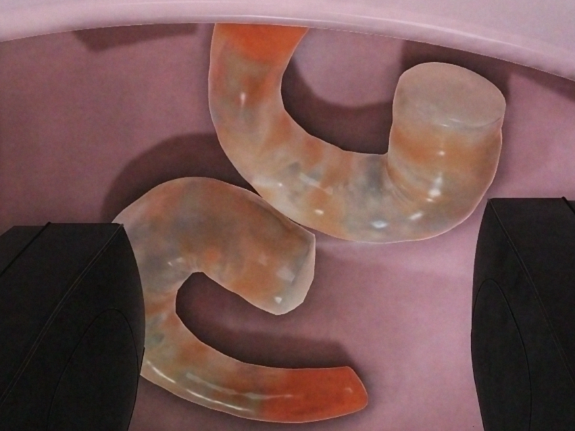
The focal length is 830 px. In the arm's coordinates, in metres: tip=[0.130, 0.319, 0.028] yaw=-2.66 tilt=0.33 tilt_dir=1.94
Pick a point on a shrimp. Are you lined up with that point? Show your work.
Shrimp: pixel (234, 250)
Where the gripper would land: (322, 114)
Gap right in the image ≈ -0.014 m
Gap up in the image ≈ -0.016 m
Image right, in the arm's axes = (cos(yaw), sin(yaw)) = (cos(-2.66), sin(-2.66)) = (-0.886, -0.463)
Image up, in the arm's axes = (-sin(yaw), cos(yaw)) = (0.463, -0.886)
Move = gap right × image right + gap up × image up = -0.014 × (-0.886, -0.463) + (-0.016) × (0.463, -0.886) = (0.005, 0.021) m
New position = tip + move = (0.130, 0.319) + (0.005, 0.021) = (0.135, 0.340) m
Distance to move = √(0.005² + 0.021²) = 0.022 m
Lined up (within 0.02 m)? 0.022 ≥ 0.02, so no
